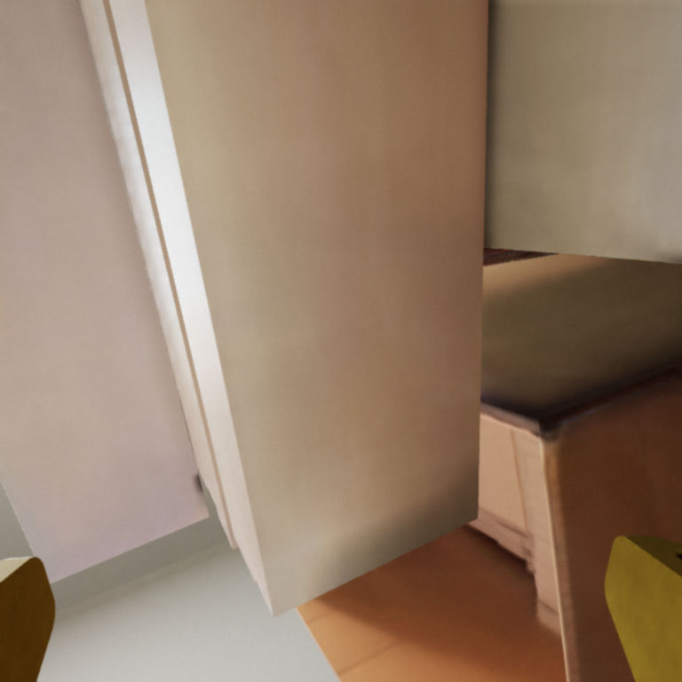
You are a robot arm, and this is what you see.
Query: How far forward along the tool axis does pixel (21, 131) sit relative to the gripper's fingertips? (in cm) Round it. Leave out the unit.
Result: 8
Query: Compute the displacement from the fingertips to the long rectangular packaging seen at (252, 95) in the end-effector frame. (in cm) Round it.
Result: left: 1 / up: 7 / forward: 1
Query: Sideways move to line up with pixel (21, 131), please. (in cm) Round it.
Result: left: 8
Query: Where is pixel (43, 119) left-right relative to the gripper fingers, and how far? (in cm) Round it.
Result: left: 7
Query: Would moving the gripper 3.9 centimeters in its pointing direction leave it still before pixel (43, 119)? True or false?
Result: true
